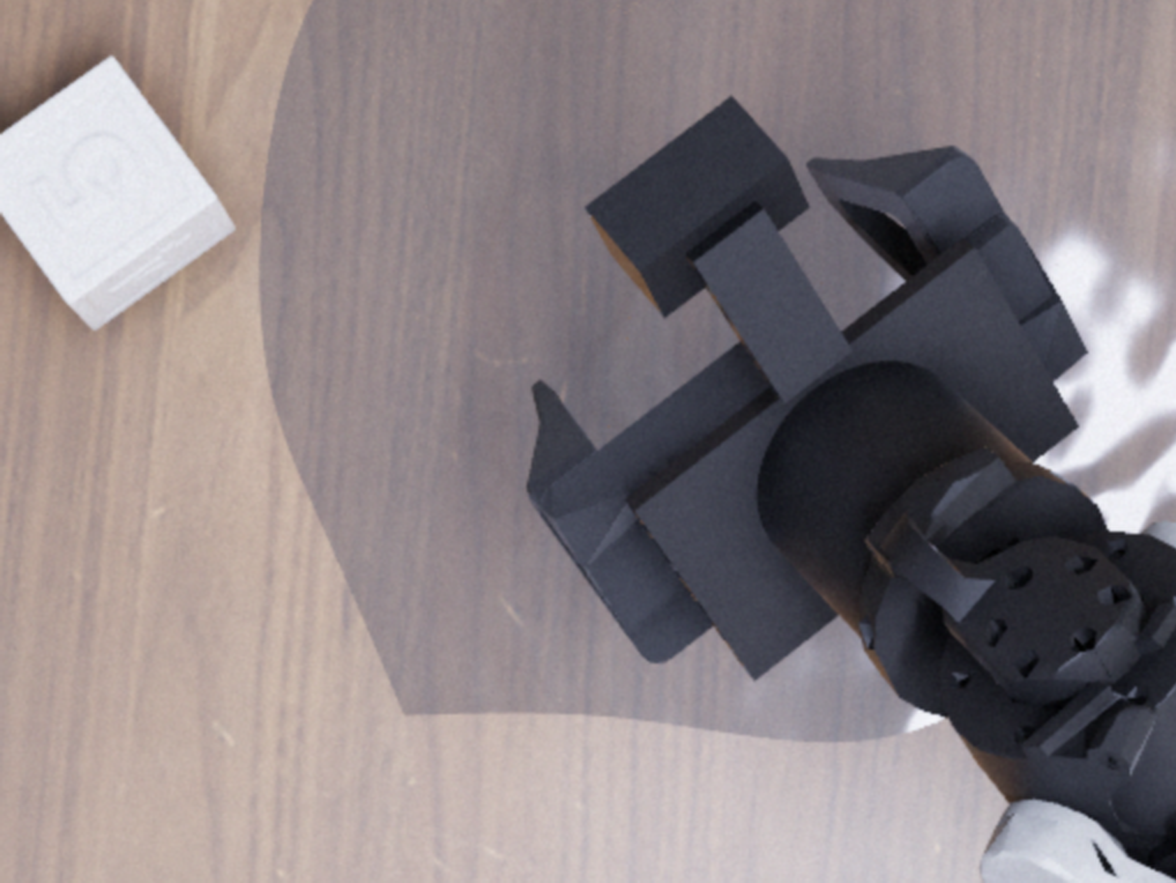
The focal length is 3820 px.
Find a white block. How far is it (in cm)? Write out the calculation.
Pixel: (86, 146)
Endpoints: (25, 249), (175, 140)
Size in pixels = sqrt((175 - 25)^2 + (249 - 140)^2) = 185 px
Actual size ≈ 5.1 cm
Distance from the camera = focal length * actual size / size in pixels = 3820 * 5.1 / 185 = 105.3 cm
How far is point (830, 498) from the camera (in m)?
0.88
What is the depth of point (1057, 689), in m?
0.79
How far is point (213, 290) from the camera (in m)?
1.11
